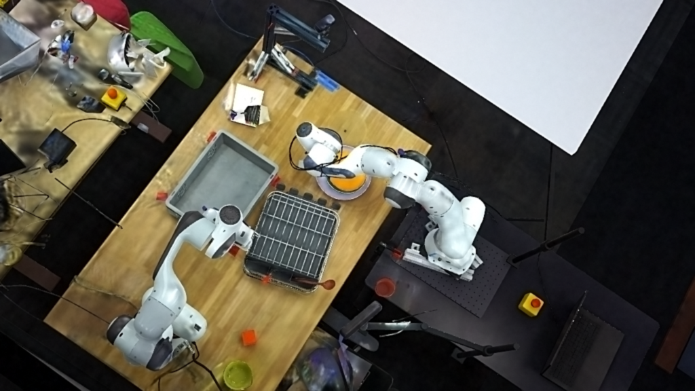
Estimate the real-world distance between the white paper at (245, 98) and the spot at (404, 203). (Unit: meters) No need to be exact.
around 1.0 metres
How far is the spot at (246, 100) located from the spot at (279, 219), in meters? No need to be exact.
around 0.5 metres
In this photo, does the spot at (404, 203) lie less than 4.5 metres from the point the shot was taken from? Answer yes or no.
yes
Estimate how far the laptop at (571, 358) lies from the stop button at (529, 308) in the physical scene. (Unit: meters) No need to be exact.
around 0.3 metres
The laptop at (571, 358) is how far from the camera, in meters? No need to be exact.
around 3.3 metres
